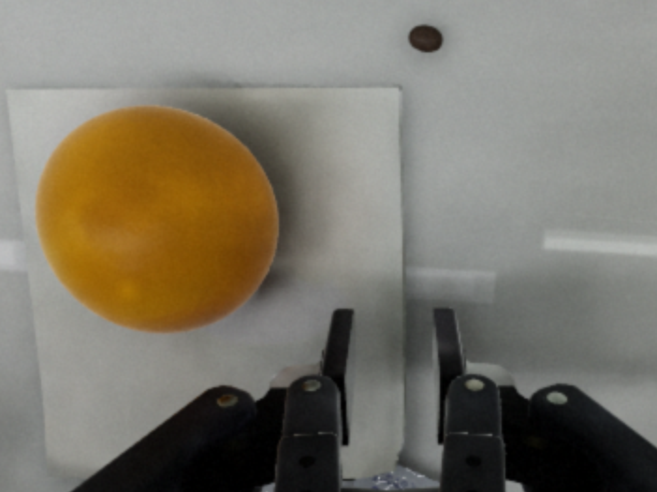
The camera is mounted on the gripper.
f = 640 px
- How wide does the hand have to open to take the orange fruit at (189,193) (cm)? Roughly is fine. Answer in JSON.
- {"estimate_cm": 6}
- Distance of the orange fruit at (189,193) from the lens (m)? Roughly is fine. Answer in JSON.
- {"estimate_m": 0.16}
